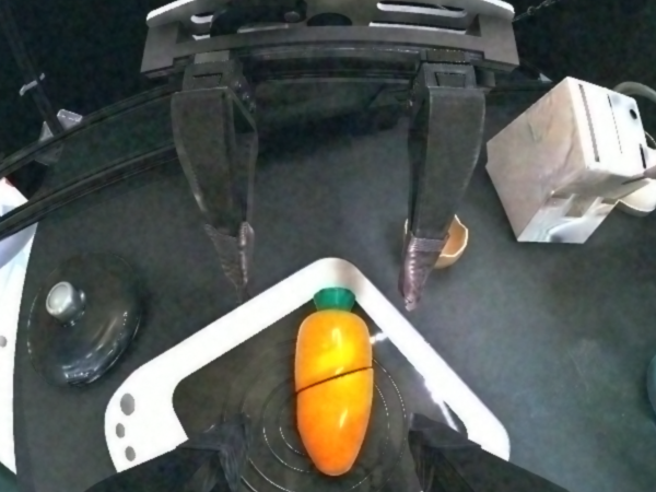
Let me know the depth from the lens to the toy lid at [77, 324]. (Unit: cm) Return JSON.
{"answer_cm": 19.3}
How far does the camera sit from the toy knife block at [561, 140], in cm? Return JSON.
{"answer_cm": 17.9}
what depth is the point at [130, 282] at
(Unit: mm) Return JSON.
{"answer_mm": 219}
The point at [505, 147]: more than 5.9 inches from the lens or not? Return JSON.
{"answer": true}
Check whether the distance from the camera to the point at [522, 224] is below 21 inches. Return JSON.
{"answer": true}
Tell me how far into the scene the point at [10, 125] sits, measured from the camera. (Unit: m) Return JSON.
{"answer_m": 0.348}
